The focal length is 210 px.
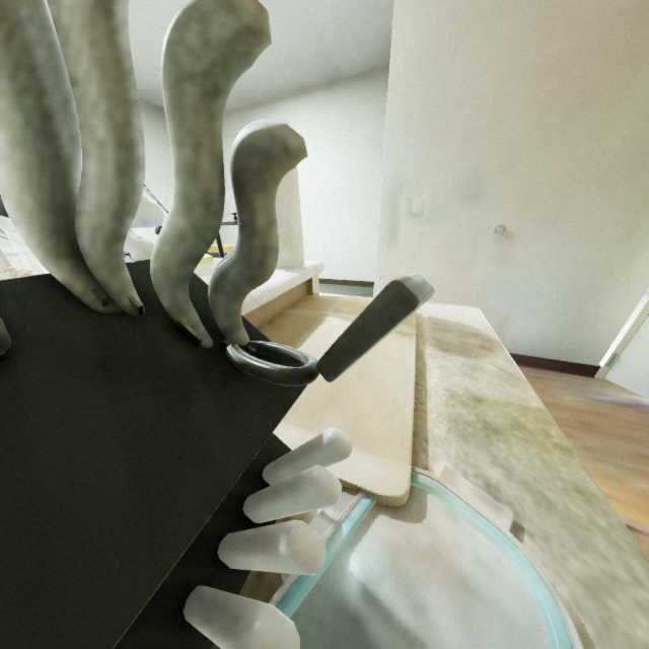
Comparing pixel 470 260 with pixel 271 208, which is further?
pixel 470 260

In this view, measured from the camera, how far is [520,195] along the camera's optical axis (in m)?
1.275

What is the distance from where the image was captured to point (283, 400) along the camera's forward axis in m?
0.112

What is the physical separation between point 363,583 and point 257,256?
223mm

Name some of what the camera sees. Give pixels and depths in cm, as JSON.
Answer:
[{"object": "knife", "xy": [280, 550], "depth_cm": 7.4}, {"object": "dark grey handle", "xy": [379, 309], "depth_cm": 5.2}]

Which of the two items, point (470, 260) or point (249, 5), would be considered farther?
point (470, 260)

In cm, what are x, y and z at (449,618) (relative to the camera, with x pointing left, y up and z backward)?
(-7.9, -18.5, -13.2)

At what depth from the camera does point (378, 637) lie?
0.127 metres

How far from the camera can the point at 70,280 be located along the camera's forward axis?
8.7 cm

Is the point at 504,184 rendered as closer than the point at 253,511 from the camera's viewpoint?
No

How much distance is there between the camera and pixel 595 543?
162 millimetres

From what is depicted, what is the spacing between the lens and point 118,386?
80 millimetres

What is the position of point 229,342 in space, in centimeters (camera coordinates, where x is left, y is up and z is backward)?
(5.1, -0.9, -11.2)

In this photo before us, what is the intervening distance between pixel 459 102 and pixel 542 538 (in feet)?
6.190

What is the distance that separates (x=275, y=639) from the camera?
2.25 inches

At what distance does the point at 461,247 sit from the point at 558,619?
1.759 metres

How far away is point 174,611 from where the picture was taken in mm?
103

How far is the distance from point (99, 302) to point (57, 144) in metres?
0.057
